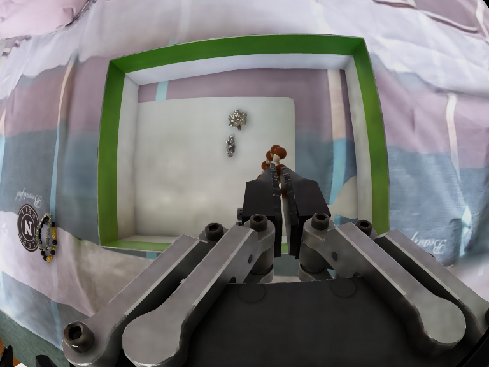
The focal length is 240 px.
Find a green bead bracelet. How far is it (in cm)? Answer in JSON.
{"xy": [39, 225], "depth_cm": 27.8}
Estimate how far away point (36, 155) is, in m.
0.299
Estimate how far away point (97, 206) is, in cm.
20.3
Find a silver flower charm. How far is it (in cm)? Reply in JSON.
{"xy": [240, 117], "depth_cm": 26.2}
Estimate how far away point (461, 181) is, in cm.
22.9
